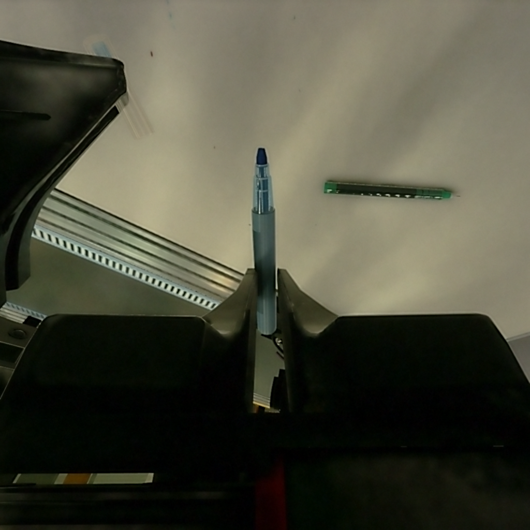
- the green pen seen at (419, 192) range from camera: 25.3 centimetres
- the blue pen seen at (264, 183) range from camera: 11.5 centimetres
- the blue pen seen at (264, 183) - width: 1.1 centimetres
